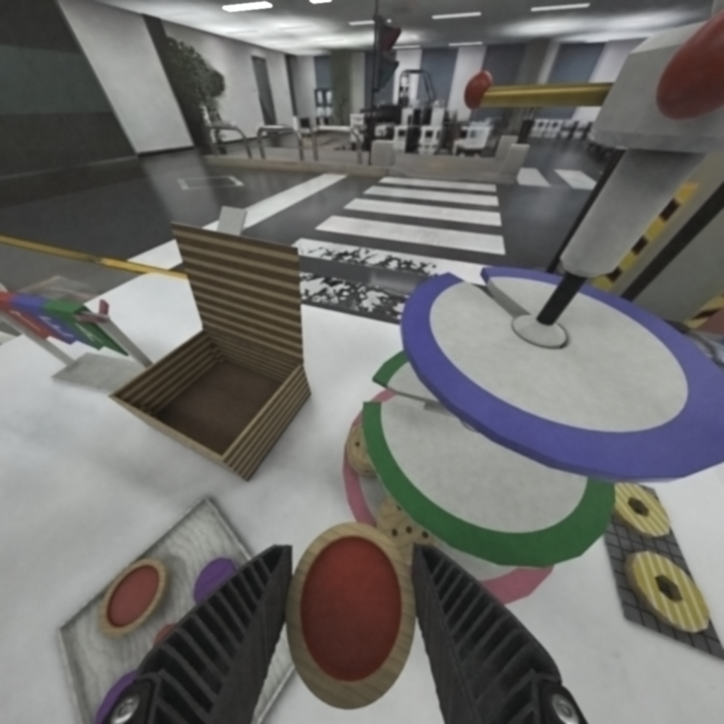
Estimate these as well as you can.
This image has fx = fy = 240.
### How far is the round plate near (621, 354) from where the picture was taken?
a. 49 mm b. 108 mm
b. 108 mm

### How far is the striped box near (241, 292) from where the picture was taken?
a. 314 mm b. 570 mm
a. 314 mm

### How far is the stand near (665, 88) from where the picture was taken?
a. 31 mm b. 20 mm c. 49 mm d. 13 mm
a. 31 mm

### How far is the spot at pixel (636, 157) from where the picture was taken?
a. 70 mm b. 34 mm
a. 70 mm

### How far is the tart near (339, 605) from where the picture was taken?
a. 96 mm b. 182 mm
a. 96 mm

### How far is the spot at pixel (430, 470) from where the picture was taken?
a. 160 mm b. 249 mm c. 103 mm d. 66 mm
a. 160 mm

